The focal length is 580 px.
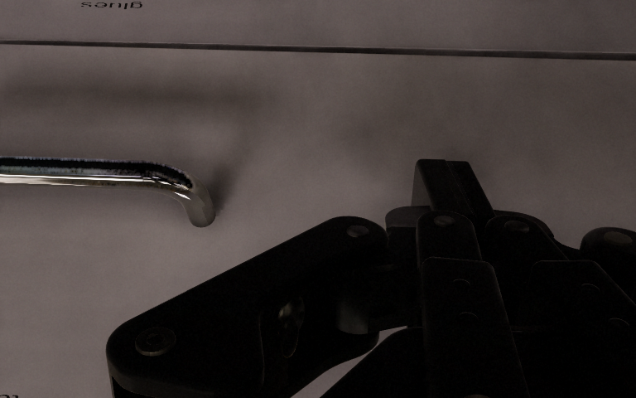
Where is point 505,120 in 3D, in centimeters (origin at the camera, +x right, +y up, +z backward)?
(6.5, 2.7, -20.1)

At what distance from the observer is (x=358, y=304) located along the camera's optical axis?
0.117 metres

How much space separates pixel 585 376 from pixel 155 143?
15.3 centimetres

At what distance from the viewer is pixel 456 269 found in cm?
9.8

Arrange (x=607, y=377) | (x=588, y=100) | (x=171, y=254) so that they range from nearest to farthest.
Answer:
1. (x=607, y=377)
2. (x=171, y=254)
3. (x=588, y=100)

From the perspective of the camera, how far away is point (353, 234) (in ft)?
0.374

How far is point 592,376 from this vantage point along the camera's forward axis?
0.267ft

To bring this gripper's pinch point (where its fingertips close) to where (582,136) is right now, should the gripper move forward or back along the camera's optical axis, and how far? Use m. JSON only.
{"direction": "forward", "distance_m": 0.029}

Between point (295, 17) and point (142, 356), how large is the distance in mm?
174

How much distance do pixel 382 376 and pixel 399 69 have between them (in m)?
0.149

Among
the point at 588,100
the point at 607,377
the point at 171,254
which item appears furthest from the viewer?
the point at 588,100

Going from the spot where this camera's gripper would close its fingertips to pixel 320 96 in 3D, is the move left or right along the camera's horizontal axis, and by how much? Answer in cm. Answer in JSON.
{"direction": "left", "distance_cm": 3.4}

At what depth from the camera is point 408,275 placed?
0.385ft

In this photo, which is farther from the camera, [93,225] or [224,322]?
[93,225]

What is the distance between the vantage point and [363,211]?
7.28 inches

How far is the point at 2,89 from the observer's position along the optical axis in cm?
20.8

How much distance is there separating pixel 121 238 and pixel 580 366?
5.44 inches

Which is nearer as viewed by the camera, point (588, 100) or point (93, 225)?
point (93, 225)

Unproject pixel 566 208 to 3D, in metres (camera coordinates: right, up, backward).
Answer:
(0.079, -0.003, -0.185)

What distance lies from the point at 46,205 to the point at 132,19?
0.276 feet

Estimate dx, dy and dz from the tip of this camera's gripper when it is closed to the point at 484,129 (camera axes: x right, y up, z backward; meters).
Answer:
(0.022, 0.022, -0.031)

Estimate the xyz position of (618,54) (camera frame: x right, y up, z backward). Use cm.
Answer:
(11.2, 5.4, -21.8)

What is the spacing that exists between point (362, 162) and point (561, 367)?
0.378 ft

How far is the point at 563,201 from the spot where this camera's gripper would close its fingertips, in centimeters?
4.7

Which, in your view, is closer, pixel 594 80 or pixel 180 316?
pixel 180 316

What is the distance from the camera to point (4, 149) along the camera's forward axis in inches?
7.73

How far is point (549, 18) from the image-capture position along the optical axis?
0.739ft
